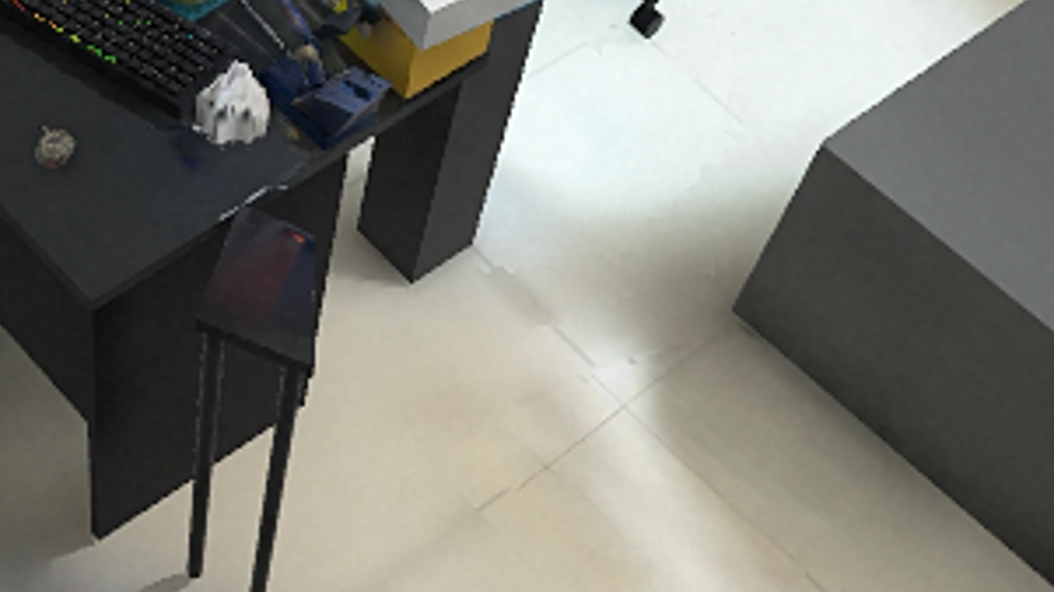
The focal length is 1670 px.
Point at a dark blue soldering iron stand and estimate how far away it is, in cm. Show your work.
Pixel: (320, 96)
Edge pixels: (266, 70), (370, 122)
Apparent size = sqrt((370 - 266)^2 + (122 - 70)^2) = 116 px
Actual size: about 14.5 cm
Distance from the camera = focal length * actual size / apparent size = 1670 * 14.5 / 116 = 208.8 cm
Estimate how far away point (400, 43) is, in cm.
201.5
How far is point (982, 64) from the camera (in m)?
2.581
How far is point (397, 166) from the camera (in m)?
2.603
